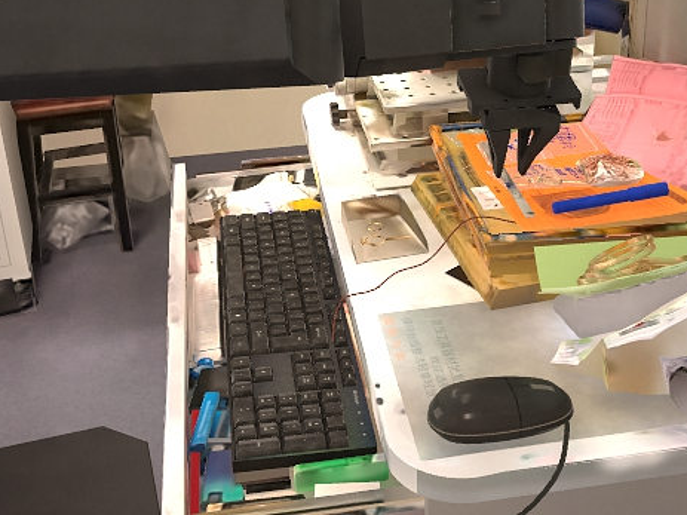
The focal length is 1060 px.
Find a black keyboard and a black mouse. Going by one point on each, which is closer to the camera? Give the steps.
Black keyboard: pixel (284, 388), depth ≈ 94.4 cm
Black mouse: pixel (490, 405), depth ≈ 78.3 cm
Compare the depths: 78.3 < 94.4
Closer: black mouse
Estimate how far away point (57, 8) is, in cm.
72.2
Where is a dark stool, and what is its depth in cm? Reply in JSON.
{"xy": [28, 149], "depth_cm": 247.1}
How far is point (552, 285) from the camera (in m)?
0.940
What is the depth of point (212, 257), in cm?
120.3
